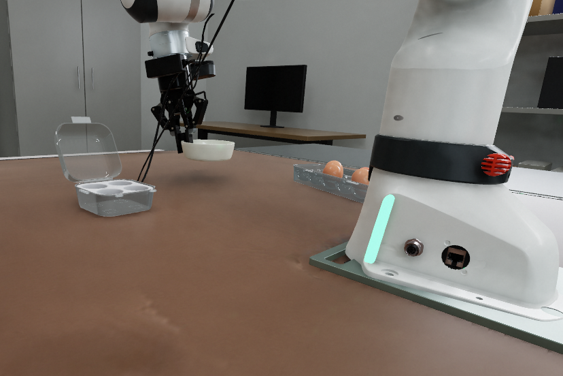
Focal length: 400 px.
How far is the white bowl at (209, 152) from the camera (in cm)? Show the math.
Physical size ≈ 10.9 cm
Edge pixels: (182, 150), (233, 150)
Size in the image = 233 - 182 = 51 px
Distance = focal length * physical size / size in the image = 400 * 10.9 / 51 = 85.5 cm
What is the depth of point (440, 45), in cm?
38.0
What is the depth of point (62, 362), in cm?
26.5
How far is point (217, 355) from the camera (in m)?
0.280
